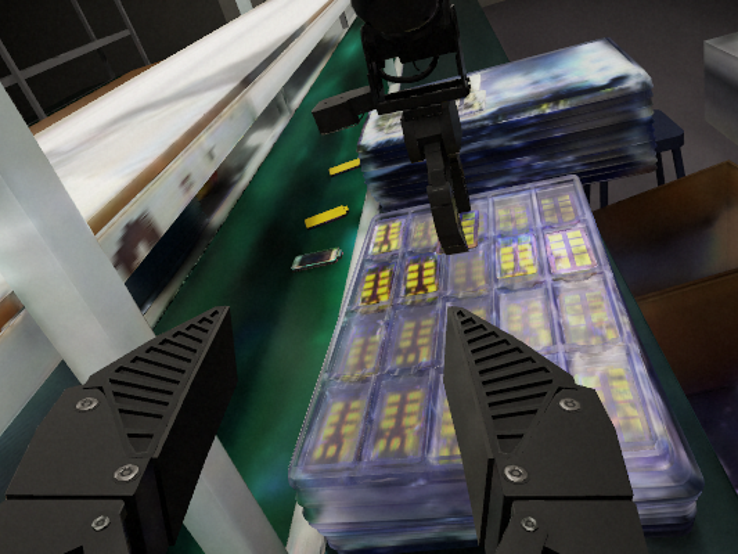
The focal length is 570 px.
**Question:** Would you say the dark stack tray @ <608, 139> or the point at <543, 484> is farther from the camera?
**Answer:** the dark stack tray @ <608, 139>

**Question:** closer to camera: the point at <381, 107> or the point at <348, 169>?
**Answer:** the point at <381, 107>

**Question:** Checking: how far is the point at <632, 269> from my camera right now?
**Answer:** 1343 millimetres

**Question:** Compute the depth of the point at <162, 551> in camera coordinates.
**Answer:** 121 millimetres

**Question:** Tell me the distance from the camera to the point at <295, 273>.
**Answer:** 1129 millimetres

